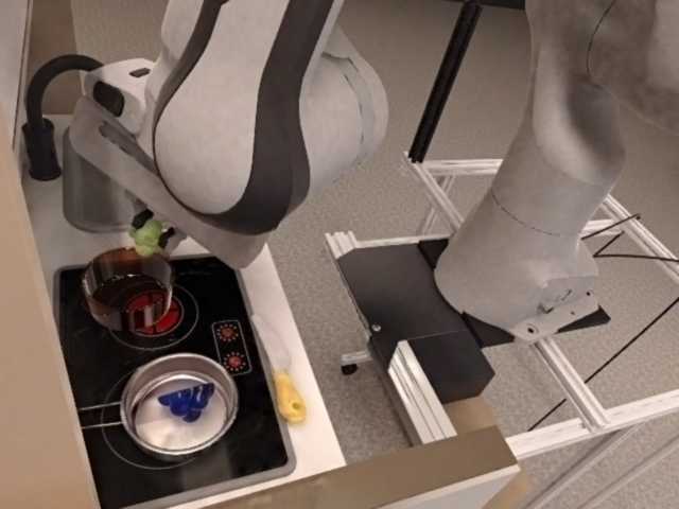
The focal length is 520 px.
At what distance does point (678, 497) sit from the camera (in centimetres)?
131.4

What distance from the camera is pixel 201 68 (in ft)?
0.864

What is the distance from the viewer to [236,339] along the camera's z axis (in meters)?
0.541

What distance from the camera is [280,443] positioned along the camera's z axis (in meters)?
0.472

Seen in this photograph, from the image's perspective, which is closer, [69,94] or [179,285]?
[179,285]

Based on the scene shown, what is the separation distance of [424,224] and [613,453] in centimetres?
87.3

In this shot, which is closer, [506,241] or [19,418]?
[19,418]

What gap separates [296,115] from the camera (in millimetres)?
268

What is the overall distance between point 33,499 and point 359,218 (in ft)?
5.179

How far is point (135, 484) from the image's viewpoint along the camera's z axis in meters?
0.421

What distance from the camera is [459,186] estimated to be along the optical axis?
2.143 meters

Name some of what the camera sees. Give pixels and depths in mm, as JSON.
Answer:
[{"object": "transparent brown pot", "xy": [117, 277], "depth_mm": 562}, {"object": "toy knife", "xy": [279, 353], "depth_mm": 540}, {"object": "blue lobed toy", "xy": [183, 403], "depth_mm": 443}, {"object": "green toy vegetable", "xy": [148, 238], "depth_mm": 505}]

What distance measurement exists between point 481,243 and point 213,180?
1.271 feet

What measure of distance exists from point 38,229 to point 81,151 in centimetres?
17.5

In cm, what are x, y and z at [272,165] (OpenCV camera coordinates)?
(-3.5, -4.6, 27.0)

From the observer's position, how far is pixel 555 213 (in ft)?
1.708

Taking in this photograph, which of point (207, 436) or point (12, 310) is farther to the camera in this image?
point (207, 436)

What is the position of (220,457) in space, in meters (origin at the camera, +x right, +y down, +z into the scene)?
(-0.103, 0.176, 0.451)
